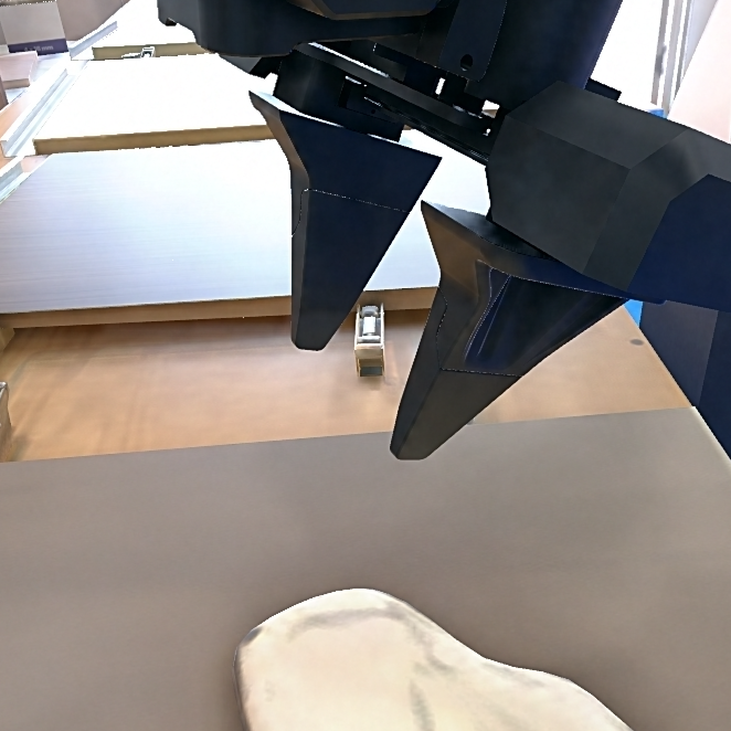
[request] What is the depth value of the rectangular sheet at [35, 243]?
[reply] approx. 61.1 cm
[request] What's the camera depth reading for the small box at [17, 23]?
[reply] approx. 182.5 cm
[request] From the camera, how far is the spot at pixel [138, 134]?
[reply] approx. 88.7 cm
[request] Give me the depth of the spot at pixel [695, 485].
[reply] approx. 34.6 cm
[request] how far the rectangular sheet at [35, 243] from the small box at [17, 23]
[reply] approx. 147.1 cm
